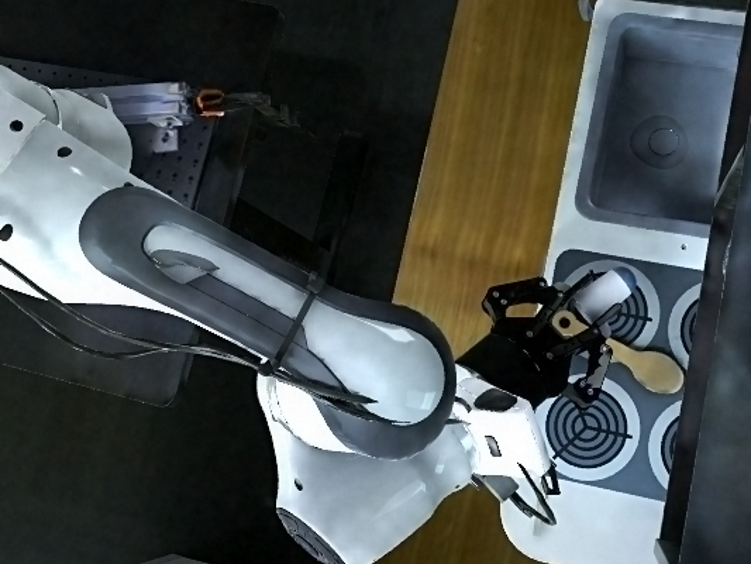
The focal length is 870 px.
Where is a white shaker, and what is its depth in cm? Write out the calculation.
Location: (600, 299)
Edges: (579, 311), (632, 273)
Size in the image = sqrt((632 - 579)**2 + (311 - 273)**2) = 65 px
Real size ~ 6.1 cm
Distance = focal length * real size / size in the image = 870 * 6.1 / 65 = 81.6 cm
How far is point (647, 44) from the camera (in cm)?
106.5
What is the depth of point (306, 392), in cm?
53.2
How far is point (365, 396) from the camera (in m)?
0.539
